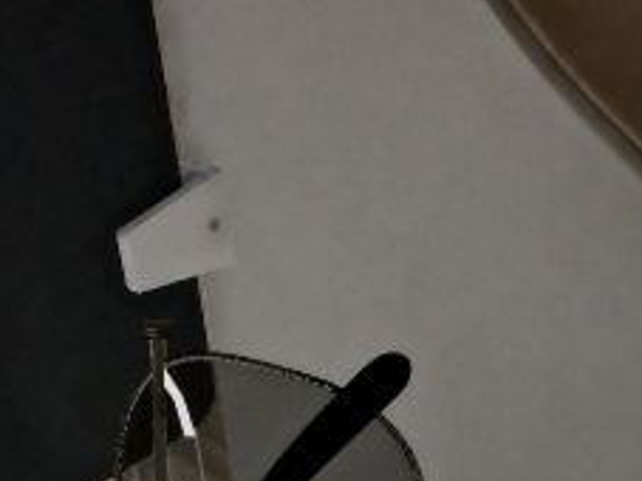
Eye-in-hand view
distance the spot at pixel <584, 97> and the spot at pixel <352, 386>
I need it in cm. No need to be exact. 11 centimeters
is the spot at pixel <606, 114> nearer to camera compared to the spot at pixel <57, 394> yep
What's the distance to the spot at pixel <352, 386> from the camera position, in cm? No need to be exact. 15 centimeters
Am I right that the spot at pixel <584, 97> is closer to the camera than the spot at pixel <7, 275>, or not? yep
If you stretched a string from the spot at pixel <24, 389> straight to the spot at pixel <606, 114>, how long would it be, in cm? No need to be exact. 30 centimeters
